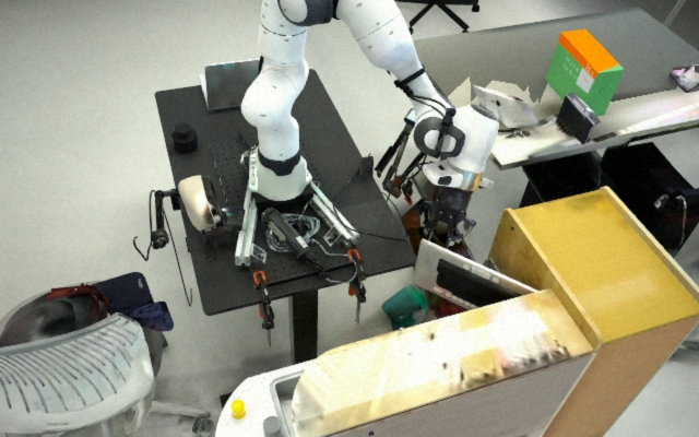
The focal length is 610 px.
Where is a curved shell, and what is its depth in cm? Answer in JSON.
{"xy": [201, 196], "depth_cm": 161.9}
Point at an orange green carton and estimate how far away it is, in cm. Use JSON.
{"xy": [581, 62], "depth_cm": 205.2}
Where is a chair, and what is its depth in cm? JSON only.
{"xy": [61, 398], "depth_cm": 157.9}
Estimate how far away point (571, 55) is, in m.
2.10
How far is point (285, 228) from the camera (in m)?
1.68
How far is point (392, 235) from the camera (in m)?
1.77
